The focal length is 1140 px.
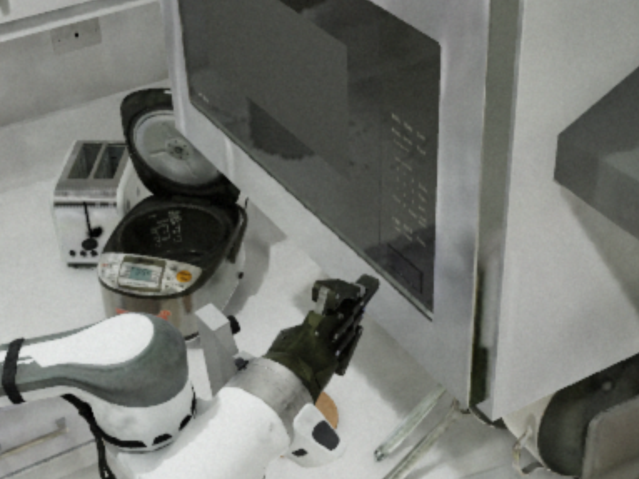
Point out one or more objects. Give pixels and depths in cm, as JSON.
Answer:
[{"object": "microwave", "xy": [257, 25], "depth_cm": 139.5}]

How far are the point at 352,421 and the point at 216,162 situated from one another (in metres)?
0.56

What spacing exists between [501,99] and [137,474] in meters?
0.48

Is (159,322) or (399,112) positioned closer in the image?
(159,322)

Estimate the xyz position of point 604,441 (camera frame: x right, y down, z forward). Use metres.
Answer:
(0.449, 0.318, 1.783)

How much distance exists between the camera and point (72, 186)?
89.14 inches

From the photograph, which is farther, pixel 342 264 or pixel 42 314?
pixel 42 314

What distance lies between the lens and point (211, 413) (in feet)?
3.50

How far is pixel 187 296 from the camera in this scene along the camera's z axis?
204.8 cm

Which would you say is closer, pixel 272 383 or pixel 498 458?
pixel 272 383

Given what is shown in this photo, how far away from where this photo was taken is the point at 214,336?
3.696 feet

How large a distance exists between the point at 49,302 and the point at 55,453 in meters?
0.30

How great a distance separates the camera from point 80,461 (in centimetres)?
228.2

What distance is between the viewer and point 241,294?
7.439 ft

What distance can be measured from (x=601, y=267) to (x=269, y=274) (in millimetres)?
1171

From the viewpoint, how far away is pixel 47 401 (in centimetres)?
216.4

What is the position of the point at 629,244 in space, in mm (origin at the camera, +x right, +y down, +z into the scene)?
(333, 6, 1227)

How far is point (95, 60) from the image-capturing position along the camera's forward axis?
260.5cm
